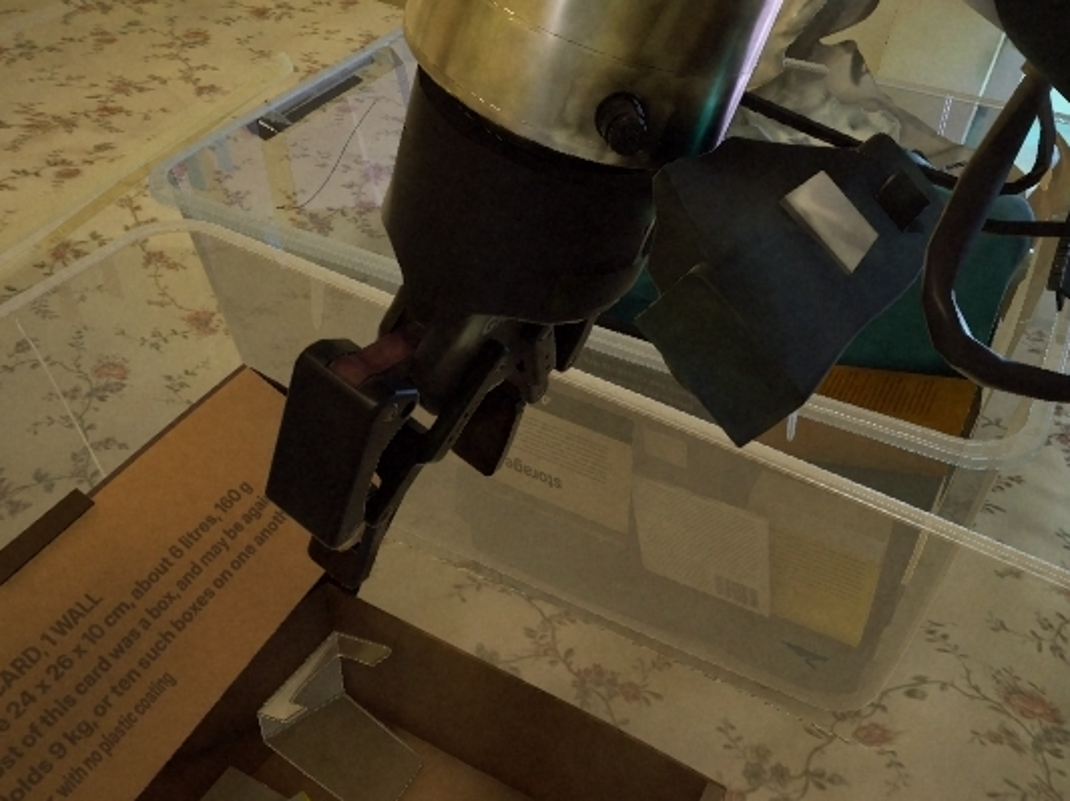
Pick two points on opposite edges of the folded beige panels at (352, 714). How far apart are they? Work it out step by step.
Actual size ≈ 9.2 cm
Edge pixels: (295, 671), (419, 766)
Size in the image = sqrt((419 - 295)^2 + (766 - 671)^2) = 156 px
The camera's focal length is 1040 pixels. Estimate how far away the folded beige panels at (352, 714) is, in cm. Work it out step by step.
Depth = focal length * actual size / size in the image = 1040 * 9.2 / 156 = 61.3 cm
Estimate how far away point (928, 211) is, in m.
0.29
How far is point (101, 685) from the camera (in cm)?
39.5
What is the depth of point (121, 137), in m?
1.13
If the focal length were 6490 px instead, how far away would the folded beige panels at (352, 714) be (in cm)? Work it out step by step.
Depth = focal length * actual size / size in the image = 6490 * 9.2 / 156 = 382.7 cm
